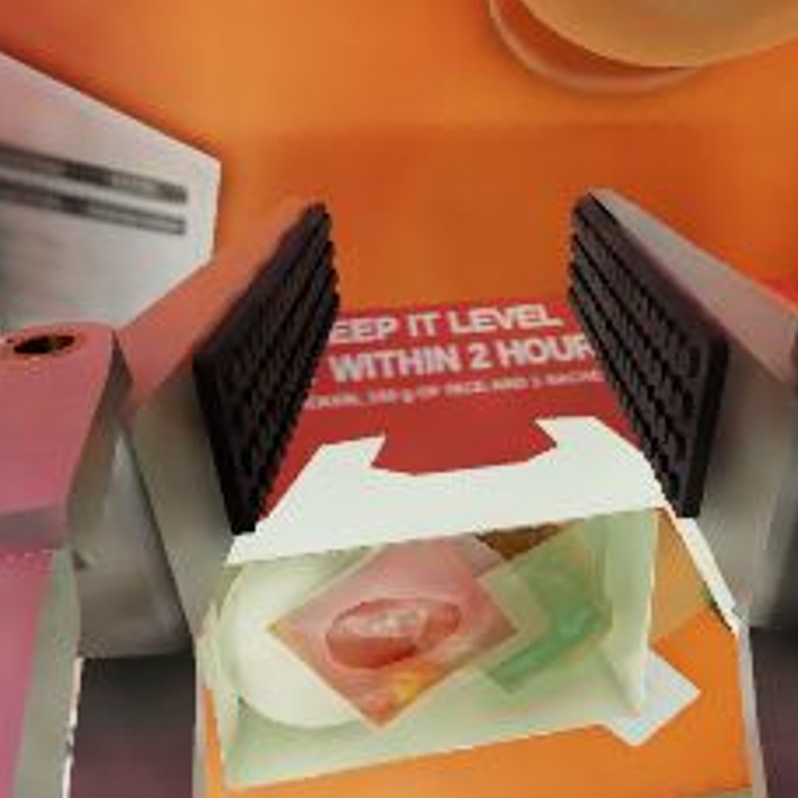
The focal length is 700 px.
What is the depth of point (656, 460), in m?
0.078
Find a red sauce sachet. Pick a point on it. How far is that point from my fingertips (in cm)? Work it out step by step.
Where the fingertips would meet: at (452, 253), depth ≈ 13.1 cm
Red sauce sachet: at (425, 642), depth ≈ 27.1 cm
Ahead = object depth - fingertip depth = 27.1 - 13.1 = 14.0 cm
Right of the fingertips ≈ -1.5 cm
Down from the fingertips ≈ 10.8 cm
Straight-line distance = √(ahead² + right² + down²) = √(14.0² + (-1.5)² + 10.8²) = 17.7 cm
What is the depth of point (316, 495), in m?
0.214
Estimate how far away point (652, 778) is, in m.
0.403
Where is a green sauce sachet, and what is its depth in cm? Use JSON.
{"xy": [610, 565], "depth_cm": 26.8}
